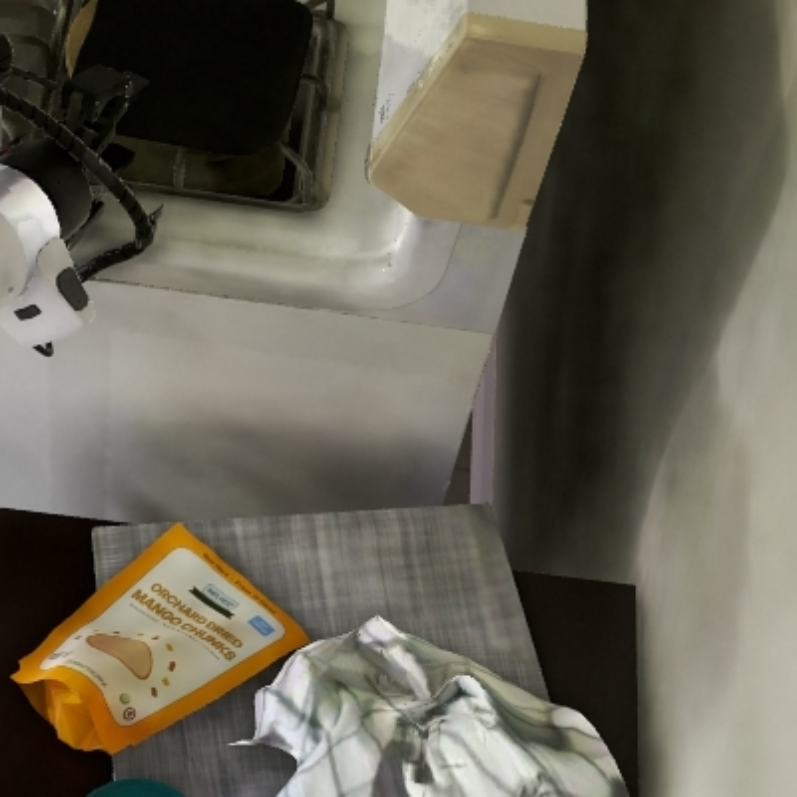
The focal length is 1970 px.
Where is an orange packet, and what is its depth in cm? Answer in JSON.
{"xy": [128, 652], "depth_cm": 141.7}
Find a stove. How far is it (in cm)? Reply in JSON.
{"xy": [313, 188], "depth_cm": 152.4}
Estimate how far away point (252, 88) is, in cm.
149.8
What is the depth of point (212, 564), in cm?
150.4
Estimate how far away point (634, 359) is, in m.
1.67
